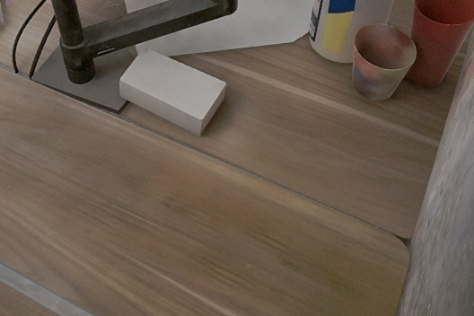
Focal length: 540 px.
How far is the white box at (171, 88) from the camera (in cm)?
82.1
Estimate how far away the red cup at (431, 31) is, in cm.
77.6
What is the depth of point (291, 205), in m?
0.690
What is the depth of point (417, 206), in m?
0.725
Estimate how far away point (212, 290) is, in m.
0.630
